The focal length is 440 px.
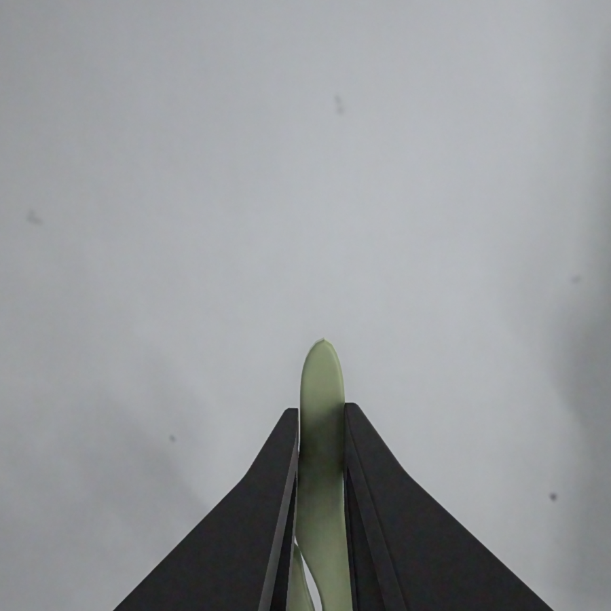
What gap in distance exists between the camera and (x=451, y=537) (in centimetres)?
5.9

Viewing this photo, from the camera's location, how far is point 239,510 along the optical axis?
68mm

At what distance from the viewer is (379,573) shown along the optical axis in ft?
0.205

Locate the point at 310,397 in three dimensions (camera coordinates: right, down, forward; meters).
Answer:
(0.001, 0.024, 0.109)

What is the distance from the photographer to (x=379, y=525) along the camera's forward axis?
0.061m

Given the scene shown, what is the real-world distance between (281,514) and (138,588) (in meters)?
0.025

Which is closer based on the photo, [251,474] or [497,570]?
[497,570]

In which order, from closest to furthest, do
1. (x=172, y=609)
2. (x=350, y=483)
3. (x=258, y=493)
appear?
(x=172, y=609)
(x=258, y=493)
(x=350, y=483)

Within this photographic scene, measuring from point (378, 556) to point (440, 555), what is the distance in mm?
11

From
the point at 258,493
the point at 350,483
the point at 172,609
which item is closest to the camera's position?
the point at 172,609

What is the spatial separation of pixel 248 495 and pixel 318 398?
0.040 metres

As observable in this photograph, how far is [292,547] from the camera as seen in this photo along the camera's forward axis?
99mm

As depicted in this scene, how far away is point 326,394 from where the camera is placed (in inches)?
4.29

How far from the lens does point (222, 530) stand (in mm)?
63

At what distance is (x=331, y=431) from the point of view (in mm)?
109

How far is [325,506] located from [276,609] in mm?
28

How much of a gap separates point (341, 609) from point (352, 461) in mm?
51

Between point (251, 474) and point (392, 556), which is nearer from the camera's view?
point (392, 556)

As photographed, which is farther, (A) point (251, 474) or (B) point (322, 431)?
(B) point (322, 431)

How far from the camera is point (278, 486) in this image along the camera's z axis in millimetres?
74

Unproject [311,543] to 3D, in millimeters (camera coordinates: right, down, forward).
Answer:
(2, 61, 111)

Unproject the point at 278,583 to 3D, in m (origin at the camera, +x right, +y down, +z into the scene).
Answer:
(-0.006, 0.057, 0.089)

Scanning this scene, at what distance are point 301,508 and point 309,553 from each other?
0.012 meters
